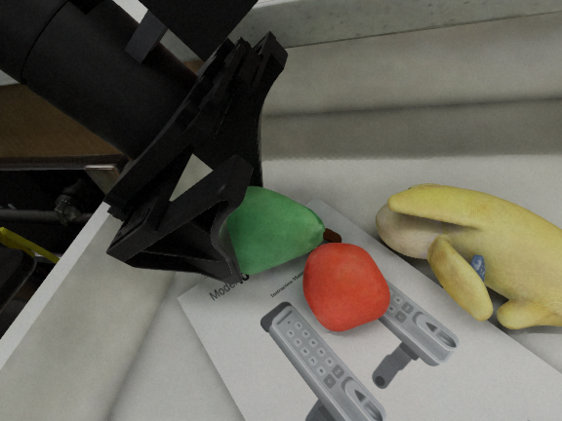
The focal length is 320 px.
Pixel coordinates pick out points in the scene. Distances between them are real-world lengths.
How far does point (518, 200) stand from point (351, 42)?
0.209 metres

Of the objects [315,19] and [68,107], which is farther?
[315,19]

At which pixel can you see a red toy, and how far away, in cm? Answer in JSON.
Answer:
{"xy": [341, 287], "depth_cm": 18.7}

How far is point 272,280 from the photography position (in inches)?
10.00

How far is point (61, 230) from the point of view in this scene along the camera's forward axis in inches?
20.79

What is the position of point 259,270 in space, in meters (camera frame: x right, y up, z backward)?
(-0.017, -0.044, -0.237)

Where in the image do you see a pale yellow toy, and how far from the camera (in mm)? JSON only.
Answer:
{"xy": [453, 231], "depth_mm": 206}

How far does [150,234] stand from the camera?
147 millimetres

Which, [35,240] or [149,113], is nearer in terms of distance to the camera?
[149,113]

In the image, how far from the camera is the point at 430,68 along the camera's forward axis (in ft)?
1.100

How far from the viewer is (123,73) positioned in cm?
13.6

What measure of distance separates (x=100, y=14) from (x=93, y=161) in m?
0.303

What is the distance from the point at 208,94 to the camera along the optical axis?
0.469 ft

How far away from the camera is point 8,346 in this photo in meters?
0.155

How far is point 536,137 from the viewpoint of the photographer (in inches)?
11.96

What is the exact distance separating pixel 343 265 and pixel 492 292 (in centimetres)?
11.0

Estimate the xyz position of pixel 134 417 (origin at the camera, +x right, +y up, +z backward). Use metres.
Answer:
(-0.097, -0.137, -0.209)

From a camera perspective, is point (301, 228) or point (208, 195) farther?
point (301, 228)

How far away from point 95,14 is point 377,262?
222 millimetres
